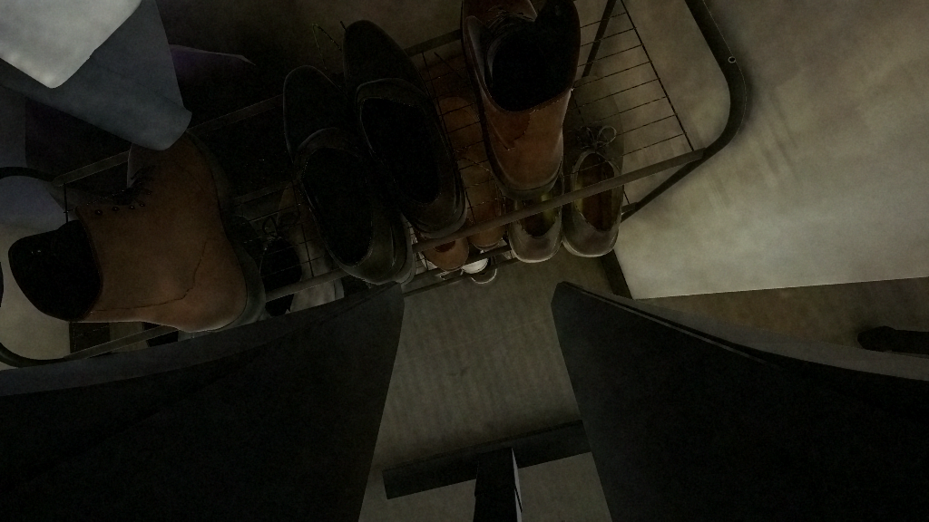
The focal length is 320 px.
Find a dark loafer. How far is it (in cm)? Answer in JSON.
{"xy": [402, 111], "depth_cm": 41.8}
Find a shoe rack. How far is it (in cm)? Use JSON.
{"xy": [739, 104], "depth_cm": 33.3}
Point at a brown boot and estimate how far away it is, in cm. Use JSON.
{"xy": [531, 72], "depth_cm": 39.3}
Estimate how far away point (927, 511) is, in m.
0.021
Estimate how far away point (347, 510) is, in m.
0.061
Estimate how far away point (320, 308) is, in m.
0.056
